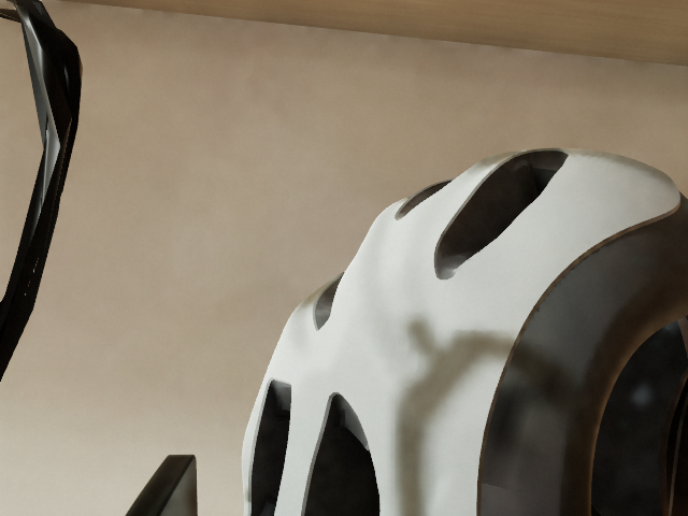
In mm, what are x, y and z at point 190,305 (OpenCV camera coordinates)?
(-193, 60, 697)

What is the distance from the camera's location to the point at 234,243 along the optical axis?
71.3cm

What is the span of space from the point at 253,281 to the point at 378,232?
1.838ft

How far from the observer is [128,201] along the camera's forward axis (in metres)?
0.72

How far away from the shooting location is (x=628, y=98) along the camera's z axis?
75.4 cm

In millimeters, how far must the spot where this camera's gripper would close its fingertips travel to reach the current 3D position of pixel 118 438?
598

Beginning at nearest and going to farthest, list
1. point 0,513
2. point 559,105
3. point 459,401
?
point 459,401 < point 0,513 < point 559,105

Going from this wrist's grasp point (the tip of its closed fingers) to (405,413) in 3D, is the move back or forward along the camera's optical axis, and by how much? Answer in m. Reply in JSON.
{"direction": "back", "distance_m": 0.053}

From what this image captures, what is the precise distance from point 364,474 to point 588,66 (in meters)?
0.78

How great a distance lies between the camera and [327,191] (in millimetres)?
726

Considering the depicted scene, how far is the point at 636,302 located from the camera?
11.4cm

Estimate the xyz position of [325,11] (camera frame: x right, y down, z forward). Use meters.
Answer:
(-0.025, -0.326, 0.733)

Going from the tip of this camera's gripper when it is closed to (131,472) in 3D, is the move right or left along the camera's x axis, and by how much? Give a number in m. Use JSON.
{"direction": "left", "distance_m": 0.257}

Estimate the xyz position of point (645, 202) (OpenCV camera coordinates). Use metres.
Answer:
(0.073, -0.013, 0.133)

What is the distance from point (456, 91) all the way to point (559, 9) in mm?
156

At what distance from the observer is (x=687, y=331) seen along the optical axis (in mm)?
252

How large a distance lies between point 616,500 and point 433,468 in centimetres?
22.7

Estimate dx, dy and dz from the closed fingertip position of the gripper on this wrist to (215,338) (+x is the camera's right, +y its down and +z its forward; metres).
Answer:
(-0.164, 0.040, 0.531)

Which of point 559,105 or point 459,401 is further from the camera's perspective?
point 559,105

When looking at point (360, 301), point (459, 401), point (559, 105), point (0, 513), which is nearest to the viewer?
point (459, 401)

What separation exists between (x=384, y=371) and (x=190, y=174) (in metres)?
0.66

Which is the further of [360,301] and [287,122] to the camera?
[287,122]

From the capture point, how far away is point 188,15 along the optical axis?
0.77m

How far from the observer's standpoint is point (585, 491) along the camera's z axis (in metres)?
0.10

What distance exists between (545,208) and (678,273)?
0.03 metres

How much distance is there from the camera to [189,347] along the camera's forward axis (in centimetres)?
68.8

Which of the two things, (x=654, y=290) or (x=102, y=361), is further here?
(x=102, y=361)
